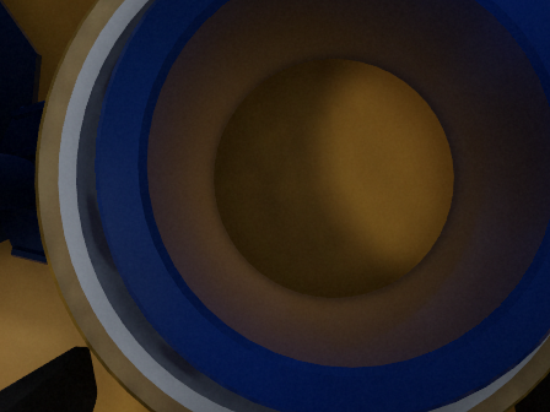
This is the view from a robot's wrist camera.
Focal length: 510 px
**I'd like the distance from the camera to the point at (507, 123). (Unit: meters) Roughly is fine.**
It's roughly 0.09 meters from the lens.

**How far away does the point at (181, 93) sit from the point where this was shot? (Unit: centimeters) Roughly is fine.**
It's roughly 8 centimeters from the lens.

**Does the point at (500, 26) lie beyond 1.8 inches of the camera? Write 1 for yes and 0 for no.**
1

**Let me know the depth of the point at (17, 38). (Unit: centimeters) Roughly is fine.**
Around 13 centimeters.

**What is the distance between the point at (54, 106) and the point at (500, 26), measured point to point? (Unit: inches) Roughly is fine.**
It's about 3 inches.

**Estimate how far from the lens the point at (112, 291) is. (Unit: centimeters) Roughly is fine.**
The depth is 8 centimeters.

